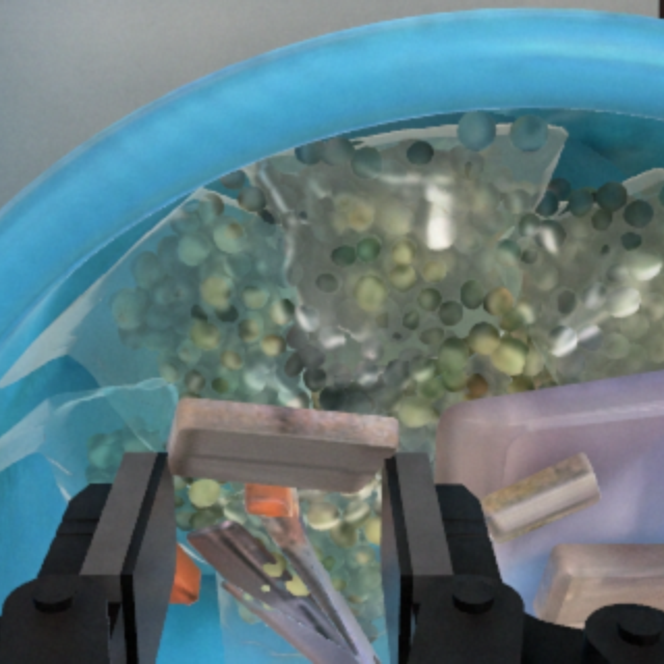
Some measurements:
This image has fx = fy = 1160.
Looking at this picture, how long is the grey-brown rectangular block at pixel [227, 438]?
At its longest, the grey-brown rectangular block at pixel [227, 438] measures roughly 0.033m.

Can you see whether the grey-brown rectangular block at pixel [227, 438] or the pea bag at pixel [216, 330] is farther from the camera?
Of the grey-brown rectangular block at pixel [227, 438] and the pea bag at pixel [216, 330], the one with the larger depth is the pea bag.

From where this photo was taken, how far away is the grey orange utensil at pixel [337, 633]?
The depth of the grey orange utensil at pixel [337, 633] is 0.293m.

